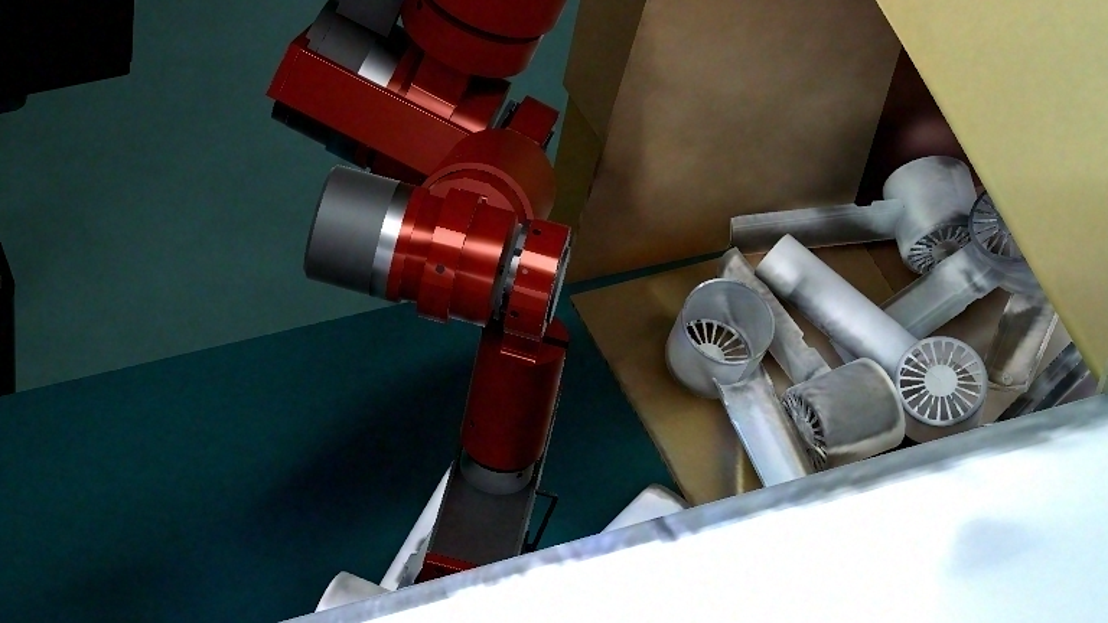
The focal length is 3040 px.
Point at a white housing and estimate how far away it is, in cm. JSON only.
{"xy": [775, 457], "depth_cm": 181.6}
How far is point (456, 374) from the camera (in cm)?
184.1
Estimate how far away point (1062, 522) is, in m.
1.279
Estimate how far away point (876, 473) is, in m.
1.281
